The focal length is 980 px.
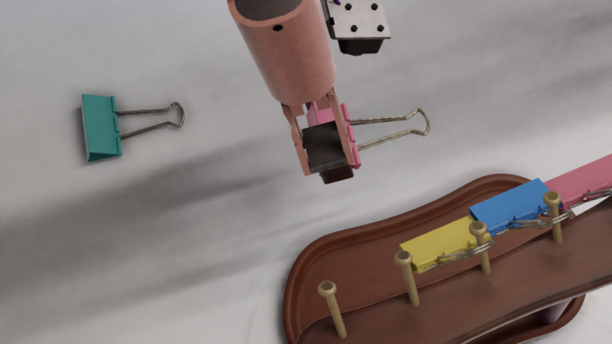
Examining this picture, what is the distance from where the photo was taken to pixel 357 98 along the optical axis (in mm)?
791

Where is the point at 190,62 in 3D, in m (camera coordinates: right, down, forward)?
(-0.095, -0.090, 0.805)

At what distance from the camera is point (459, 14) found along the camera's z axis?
32.00 inches

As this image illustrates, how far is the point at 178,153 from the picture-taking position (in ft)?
2.556

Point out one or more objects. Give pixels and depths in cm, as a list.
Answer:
- blue binder clip [502, 216]: 61.0 cm
- pink binder clip [346, 122]: 67.7 cm
- teal binder clip [105, 123]: 77.7 cm

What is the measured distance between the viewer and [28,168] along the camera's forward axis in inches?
30.63

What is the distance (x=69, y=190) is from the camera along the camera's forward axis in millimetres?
771

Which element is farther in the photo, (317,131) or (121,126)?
(121,126)

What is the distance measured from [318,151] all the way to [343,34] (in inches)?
3.03

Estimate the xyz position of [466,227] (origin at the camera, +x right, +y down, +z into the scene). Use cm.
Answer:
(10.1, 3.5, 61.4)

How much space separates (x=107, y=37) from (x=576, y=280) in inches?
17.53

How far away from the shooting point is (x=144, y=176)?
30.45 inches

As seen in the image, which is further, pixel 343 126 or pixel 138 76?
pixel 138 76

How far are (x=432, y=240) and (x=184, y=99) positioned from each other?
0.274 metres

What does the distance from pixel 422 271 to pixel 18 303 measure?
32.7cm

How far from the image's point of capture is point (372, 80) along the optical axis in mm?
795

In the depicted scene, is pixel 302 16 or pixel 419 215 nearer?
pixel 302 16

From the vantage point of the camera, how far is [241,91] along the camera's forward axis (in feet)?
2.609
